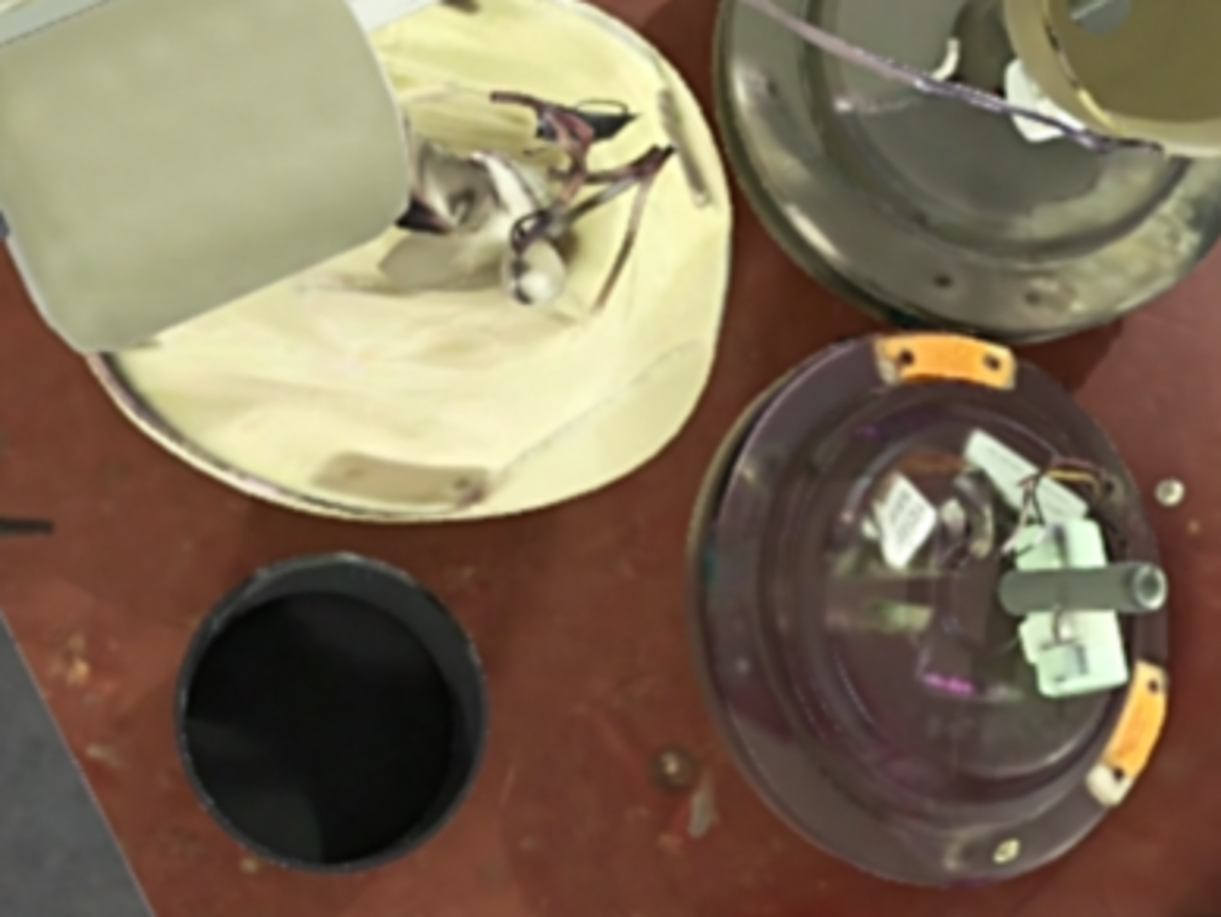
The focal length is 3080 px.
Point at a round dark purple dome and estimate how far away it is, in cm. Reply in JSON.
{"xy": [999, 617], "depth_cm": 110.1}
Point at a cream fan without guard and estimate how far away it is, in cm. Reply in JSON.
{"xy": [262, 296], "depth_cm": 112.5}
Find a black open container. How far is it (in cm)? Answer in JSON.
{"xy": [274, 695], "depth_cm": 115.6}
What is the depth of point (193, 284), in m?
0.853
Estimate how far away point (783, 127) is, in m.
1.152
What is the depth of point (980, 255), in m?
1.146
